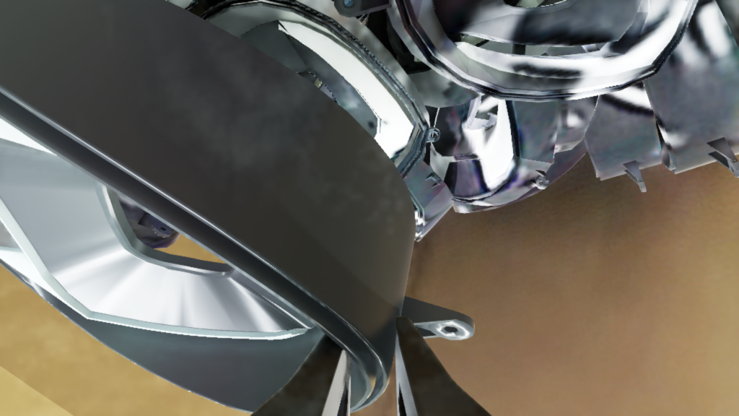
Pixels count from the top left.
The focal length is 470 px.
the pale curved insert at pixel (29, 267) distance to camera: 0.143 m
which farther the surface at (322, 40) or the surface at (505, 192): The surface at (505, 192)
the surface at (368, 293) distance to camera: 0.094 m
